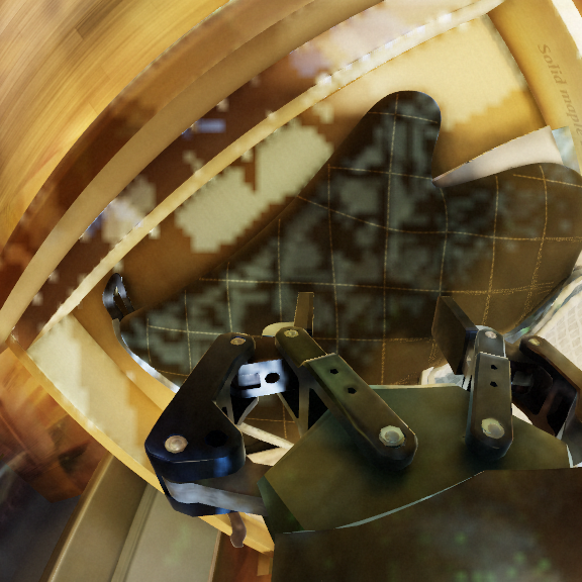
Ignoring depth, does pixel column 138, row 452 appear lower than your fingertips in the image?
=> Yes.
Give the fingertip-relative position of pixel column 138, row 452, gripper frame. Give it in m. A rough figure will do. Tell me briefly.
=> Move the gripper 0.18 m left, 0.15 m down and 0.01 m forward.
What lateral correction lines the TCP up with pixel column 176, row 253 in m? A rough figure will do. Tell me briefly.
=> It comes to 0.13 m left.
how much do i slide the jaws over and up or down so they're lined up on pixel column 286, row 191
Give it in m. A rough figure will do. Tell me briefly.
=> Move 0.05 m left and 0.05 m up to align with pixel column 286, row 191.
